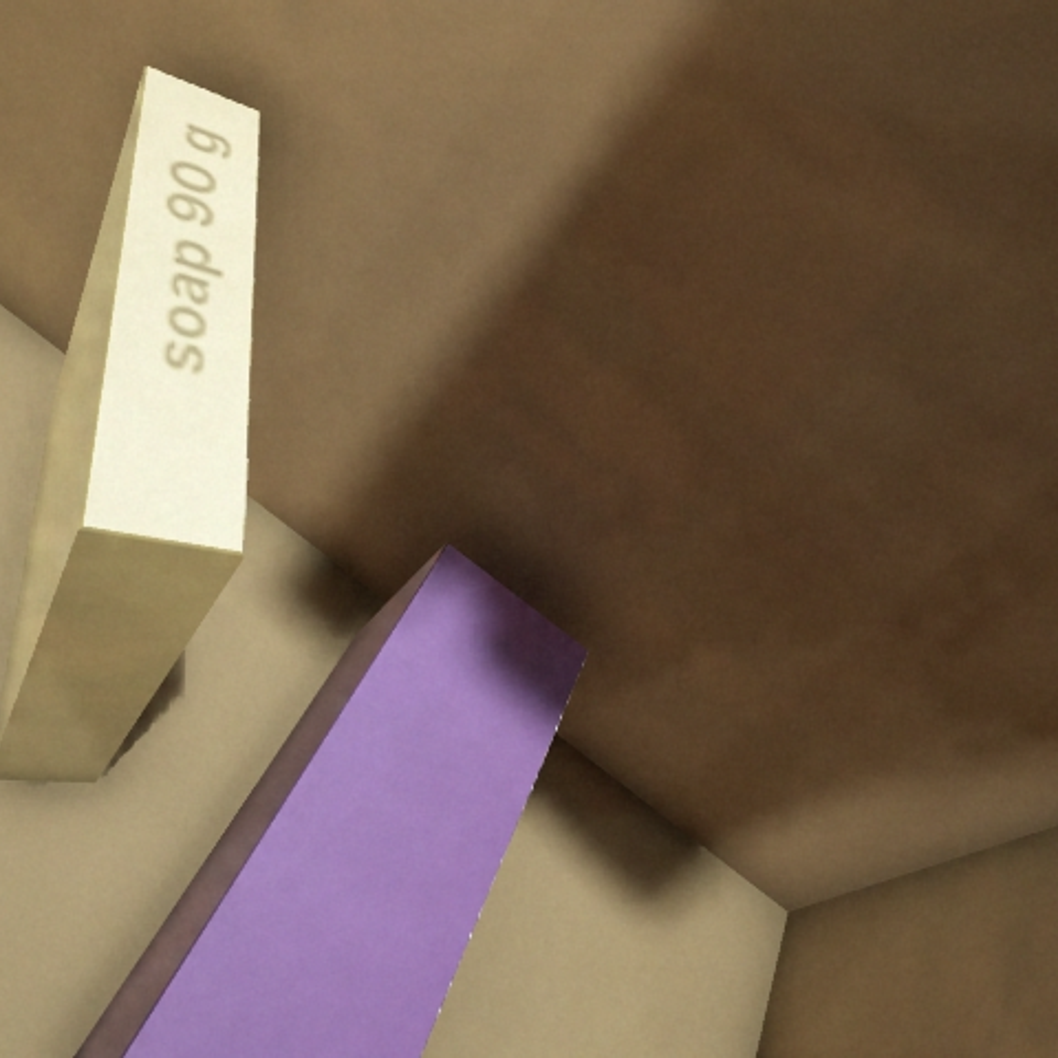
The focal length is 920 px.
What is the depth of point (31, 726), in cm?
14.4
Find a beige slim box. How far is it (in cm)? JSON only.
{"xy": [150, 430], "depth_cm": 10.8}
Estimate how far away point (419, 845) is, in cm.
15.0
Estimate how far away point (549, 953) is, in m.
0.204
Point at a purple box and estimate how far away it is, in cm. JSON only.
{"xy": [461, 691], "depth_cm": 16.9}
